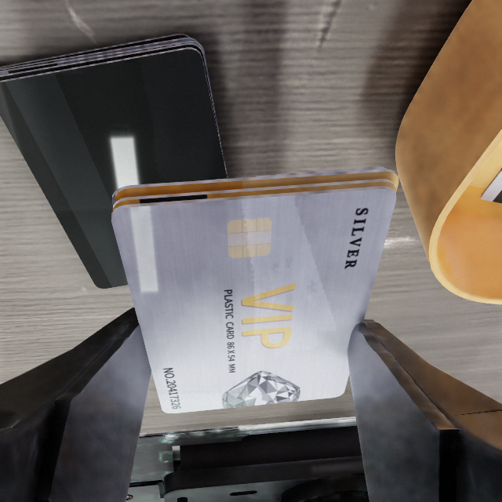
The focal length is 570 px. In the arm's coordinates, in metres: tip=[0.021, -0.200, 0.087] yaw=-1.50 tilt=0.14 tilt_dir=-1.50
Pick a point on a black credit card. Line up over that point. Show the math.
Black credit card: pixel (178, 35)
Spot straight below the gripper: (234, 172)
Error right in the picture ~ -0.013 m
Error up in the picture ~ 0.047 m
Picture right, in the arm's axes = (cos(yaw), sin(yaw)) = (cos(-1.50), sin(-1.50)) = (0.071, -0.997)
Picture up, in the arm's axes = (-sin(yaw), cos(yaw)) = (0.997, 0.071)
Move = error right * picture right + error up * picture up = -0.013 * (0.071, -0.997) + 0.047 * (0.997, 0.071) = (0.046, 0.016) m
New position = tip + move = (0.021, -0.200) + (0.046, 0.016) = (0.067, -0.184) m
Distance to move = sqrt(0.046**2 + 0.016**2) = 0.049 m
Lined up already (within 0.02 m)? 0.049 >= 0.02, so no
